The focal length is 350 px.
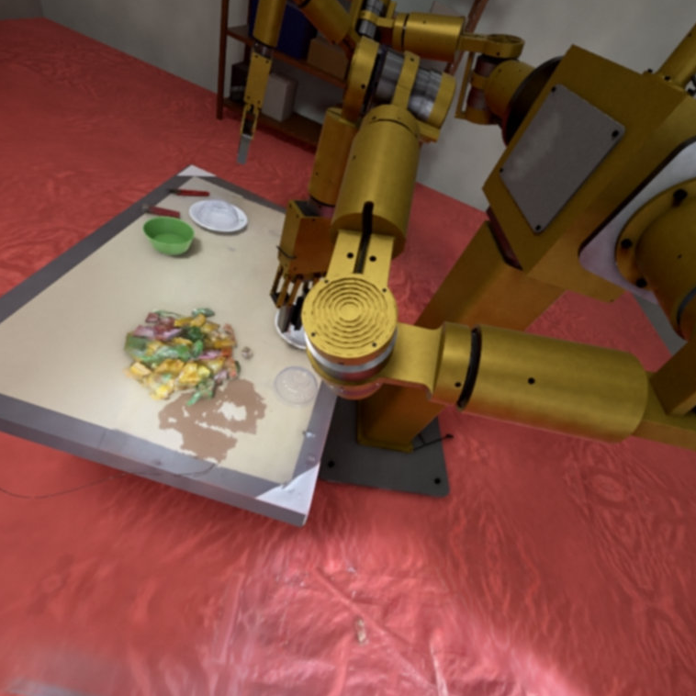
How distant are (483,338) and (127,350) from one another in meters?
0.537

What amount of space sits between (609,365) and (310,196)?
368mm

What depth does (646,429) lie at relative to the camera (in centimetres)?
28.0

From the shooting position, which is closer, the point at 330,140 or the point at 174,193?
the point at 330,140

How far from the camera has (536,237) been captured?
0.541m

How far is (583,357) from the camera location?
0.277 meters

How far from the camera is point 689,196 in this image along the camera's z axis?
36.2 cm

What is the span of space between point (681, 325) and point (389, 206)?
29.3 centimetres

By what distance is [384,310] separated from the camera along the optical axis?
10.48 inches

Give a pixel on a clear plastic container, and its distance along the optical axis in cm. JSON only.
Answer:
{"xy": [300, 376], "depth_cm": 61.1}

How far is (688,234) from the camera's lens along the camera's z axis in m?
0.335

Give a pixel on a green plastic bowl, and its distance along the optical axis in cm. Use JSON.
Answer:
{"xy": [167, 232], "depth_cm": 76.8}

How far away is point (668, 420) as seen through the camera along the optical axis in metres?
0.275

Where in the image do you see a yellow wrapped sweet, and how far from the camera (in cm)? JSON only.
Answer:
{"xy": [168, 384], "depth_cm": 54.4}

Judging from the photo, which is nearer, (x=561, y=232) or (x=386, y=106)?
(x=386, y=106)

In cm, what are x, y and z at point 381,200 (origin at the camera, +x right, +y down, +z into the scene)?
(2.7, -11.7, 27.6)

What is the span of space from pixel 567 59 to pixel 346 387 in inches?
26.41

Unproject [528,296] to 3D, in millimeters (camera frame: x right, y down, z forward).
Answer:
(345, -100, 667)

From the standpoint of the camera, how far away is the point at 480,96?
83.7 cm

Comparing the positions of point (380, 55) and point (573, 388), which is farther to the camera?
point (380, 55)
